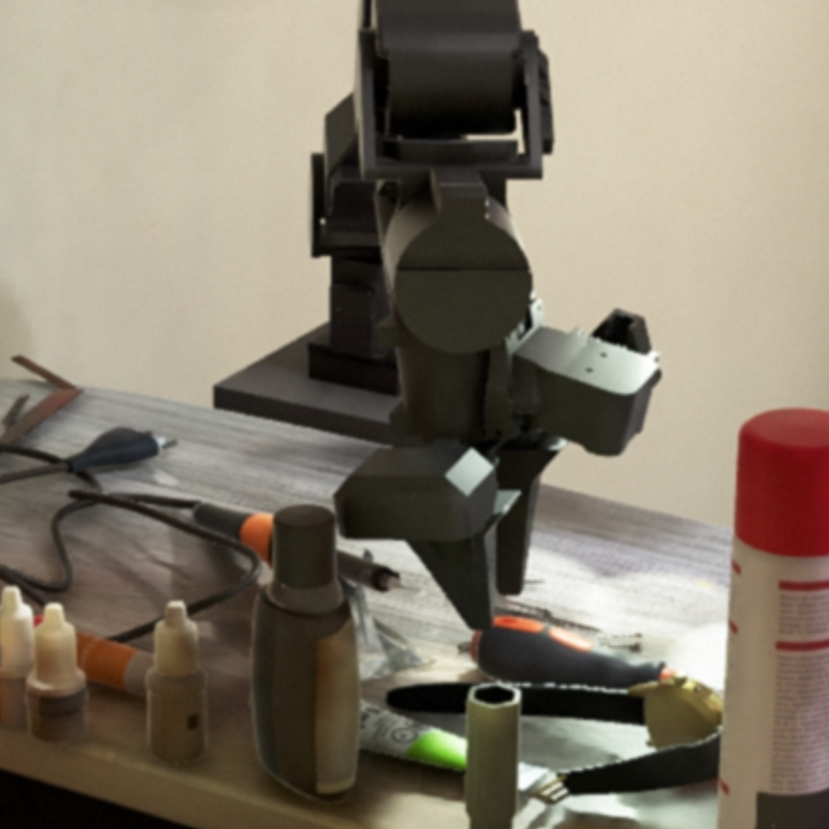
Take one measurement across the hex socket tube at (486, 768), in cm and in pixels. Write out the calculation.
True size: about 2.1 cm
Endpoints: (465, 768), (517, 768)
Size in the image = 517 - 465 = 52 px
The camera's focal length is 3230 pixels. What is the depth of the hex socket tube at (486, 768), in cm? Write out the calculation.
Distance from the camera = focal length * true size / size in the image = 3230 * 2.1 / 52 = 130.4 cm
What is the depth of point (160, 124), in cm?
208.5
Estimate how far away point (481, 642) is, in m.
1.482
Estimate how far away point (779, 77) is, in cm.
300.1
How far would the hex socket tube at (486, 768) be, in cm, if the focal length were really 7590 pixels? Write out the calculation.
Distance from the camera = focal length * true size / size in the image = 7590 * 2.1 / 52 = 306.5 cm
